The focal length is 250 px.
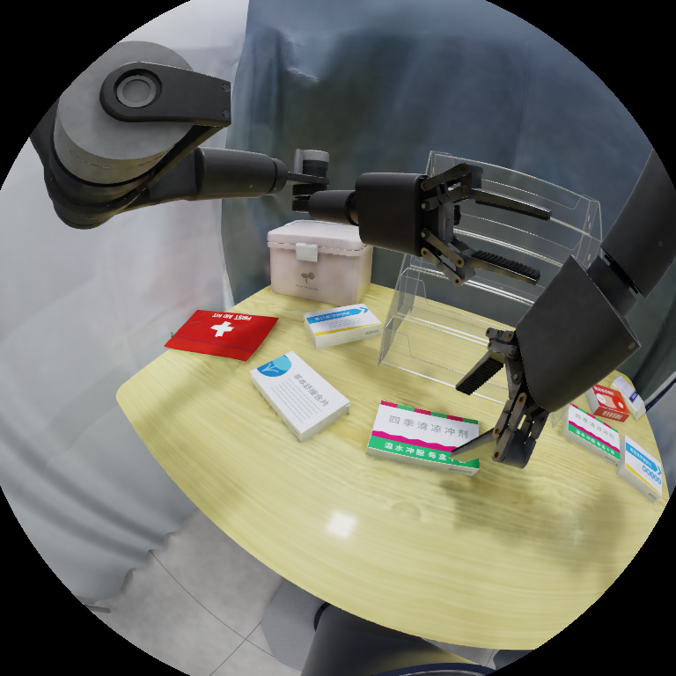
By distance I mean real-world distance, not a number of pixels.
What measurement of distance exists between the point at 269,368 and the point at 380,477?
208mm

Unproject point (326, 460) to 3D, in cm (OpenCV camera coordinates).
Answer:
(-1.2, 13.7, 26.2)

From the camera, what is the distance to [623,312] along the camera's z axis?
3.25 inches

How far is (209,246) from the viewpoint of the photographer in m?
0.463

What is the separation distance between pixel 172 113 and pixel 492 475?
1.331 feet

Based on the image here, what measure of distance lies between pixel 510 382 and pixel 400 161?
50.5 cm

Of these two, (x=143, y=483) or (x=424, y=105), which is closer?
(x=424, y=105)

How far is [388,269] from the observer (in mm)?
632

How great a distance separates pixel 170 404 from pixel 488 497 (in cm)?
43.4

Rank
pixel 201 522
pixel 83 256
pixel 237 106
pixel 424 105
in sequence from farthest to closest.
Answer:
1. pixel 201 522
2. pixel 424 105
3. pixel 237 106
4. pixel 83 256

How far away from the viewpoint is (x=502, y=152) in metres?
0.318

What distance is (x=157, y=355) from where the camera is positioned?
472mm

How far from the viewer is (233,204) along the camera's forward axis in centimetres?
47.4

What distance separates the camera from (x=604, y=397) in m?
0.277

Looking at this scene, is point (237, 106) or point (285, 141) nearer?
point (237, 106)

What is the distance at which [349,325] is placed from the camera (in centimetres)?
43.6

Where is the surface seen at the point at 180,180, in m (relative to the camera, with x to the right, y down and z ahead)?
(-0.150, -0.150, 0.176)

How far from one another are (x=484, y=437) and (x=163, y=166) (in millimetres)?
323

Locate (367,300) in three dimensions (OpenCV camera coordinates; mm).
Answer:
(67, -84, 567)

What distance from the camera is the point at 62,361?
0.266 m

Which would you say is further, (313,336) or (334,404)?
(313,336)

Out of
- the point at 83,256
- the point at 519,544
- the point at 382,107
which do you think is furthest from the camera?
the point at 382,107

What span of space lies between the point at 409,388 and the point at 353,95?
586 millimetres
